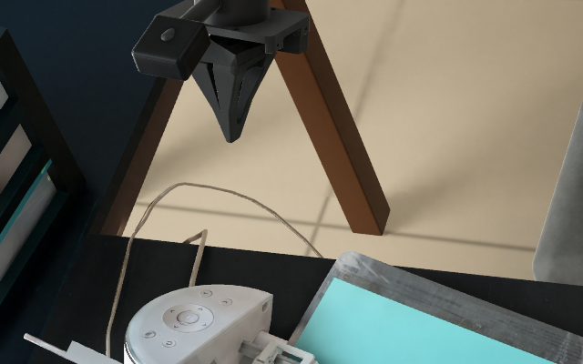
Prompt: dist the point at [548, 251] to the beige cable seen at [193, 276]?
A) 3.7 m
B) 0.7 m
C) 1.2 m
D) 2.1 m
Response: B

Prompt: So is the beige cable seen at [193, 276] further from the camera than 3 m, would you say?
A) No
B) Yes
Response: A

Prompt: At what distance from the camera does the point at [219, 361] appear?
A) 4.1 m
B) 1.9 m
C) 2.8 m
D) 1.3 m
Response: D

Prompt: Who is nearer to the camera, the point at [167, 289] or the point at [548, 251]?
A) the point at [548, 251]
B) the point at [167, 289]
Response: B

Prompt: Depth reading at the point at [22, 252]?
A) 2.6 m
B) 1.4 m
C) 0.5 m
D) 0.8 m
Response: B

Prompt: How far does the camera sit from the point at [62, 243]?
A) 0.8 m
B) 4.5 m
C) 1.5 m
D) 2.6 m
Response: C

